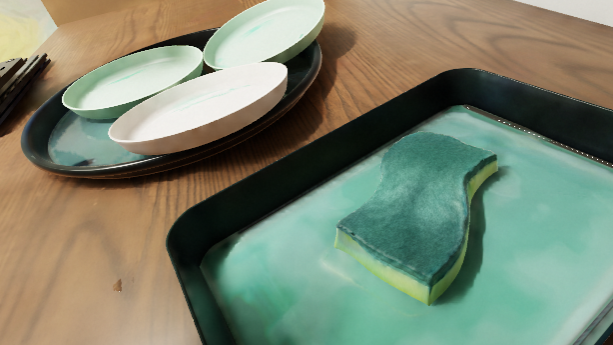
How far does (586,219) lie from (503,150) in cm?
7.3

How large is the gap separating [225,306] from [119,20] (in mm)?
913

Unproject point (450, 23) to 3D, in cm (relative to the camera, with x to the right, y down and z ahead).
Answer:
(20.6, -21.0, 48.6)

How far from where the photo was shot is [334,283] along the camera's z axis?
0.21 metres

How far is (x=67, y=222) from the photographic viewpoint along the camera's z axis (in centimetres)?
32.2

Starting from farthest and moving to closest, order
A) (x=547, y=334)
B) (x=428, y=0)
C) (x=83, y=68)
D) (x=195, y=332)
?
(x=83, y=68) → (x=428, y=0) → (x=195, y=332) → (x=547, y=334)

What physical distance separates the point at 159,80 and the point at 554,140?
1.564 feet

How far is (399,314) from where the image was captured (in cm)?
18.6

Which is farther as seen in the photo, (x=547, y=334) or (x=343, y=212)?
(x=343, y=212)

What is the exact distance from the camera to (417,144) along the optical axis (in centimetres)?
25.4

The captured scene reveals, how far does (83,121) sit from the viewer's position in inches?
18.34

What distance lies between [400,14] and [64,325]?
1.816 ft

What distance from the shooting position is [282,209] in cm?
26.0

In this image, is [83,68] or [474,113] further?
[83,68]

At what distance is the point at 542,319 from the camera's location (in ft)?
0.55

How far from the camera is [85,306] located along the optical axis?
0.819ft

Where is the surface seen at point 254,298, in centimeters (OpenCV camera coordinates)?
(-2.8, 7.0, 21.2)
